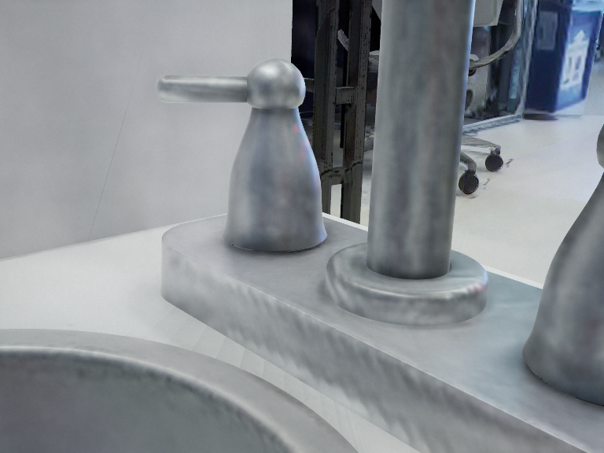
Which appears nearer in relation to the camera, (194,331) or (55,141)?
(194,331)

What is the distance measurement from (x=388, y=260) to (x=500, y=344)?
0.099 ft

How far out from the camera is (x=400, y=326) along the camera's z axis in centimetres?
14.6

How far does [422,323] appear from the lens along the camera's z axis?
14.7 cm

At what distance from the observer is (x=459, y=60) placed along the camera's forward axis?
0.142m

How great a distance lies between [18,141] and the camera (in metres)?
0.219

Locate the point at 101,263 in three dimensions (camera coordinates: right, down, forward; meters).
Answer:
(-0.065, 0.012, 0.223)

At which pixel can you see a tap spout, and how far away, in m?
[431,38], 0.138 m

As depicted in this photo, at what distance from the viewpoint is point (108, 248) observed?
23.6 cm

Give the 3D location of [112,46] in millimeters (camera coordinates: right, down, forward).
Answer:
(-64, -61, 232)

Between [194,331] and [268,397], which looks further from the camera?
[194,331]

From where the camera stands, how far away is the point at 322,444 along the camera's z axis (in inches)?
4.98

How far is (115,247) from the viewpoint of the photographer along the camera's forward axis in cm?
23.8

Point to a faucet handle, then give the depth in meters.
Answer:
(294, 219), 0.189 meters

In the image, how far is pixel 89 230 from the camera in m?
0.243

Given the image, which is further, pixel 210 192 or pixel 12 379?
pixel 210 192

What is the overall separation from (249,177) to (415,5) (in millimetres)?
69

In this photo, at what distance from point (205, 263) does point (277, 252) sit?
0.069 ft

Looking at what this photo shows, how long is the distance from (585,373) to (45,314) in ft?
0.443
